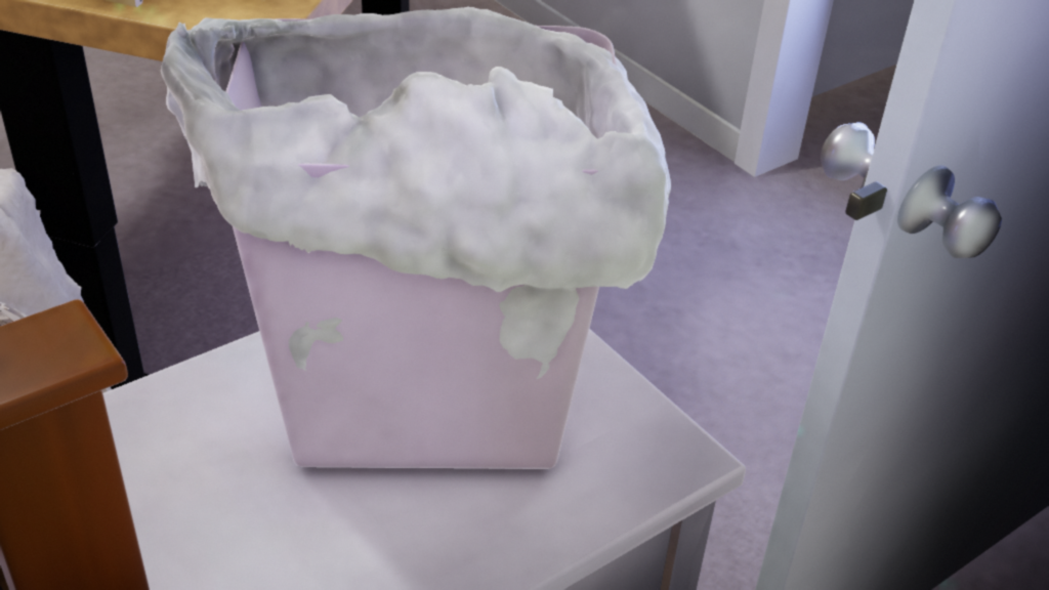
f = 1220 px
[request] Could a parallel gripper set to 200mm close around the lined trash bin?
[reply] no
